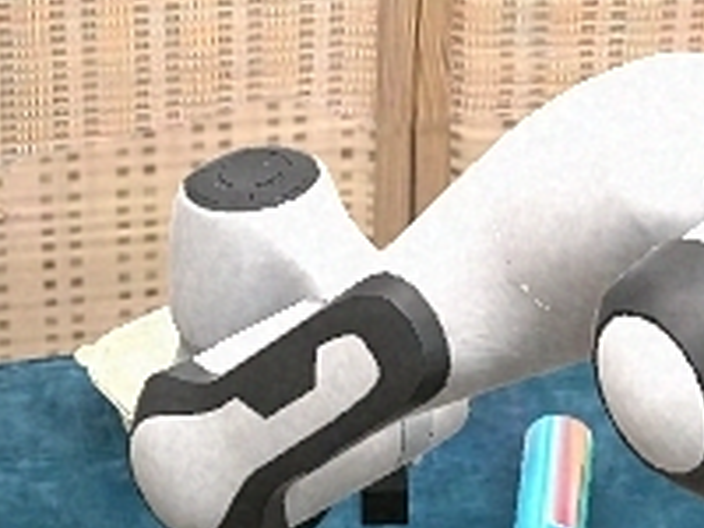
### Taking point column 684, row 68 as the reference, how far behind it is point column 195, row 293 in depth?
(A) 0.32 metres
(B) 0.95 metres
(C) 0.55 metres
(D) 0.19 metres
A

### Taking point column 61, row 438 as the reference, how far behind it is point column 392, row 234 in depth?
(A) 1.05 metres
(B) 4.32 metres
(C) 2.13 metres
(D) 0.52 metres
D

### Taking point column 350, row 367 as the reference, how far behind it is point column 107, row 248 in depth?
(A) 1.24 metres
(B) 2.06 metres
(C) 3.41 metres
A

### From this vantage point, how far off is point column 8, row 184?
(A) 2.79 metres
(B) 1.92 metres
A

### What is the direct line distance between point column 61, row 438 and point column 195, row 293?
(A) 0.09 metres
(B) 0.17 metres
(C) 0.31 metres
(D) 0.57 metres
D

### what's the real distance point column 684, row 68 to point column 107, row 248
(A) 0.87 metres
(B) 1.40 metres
B

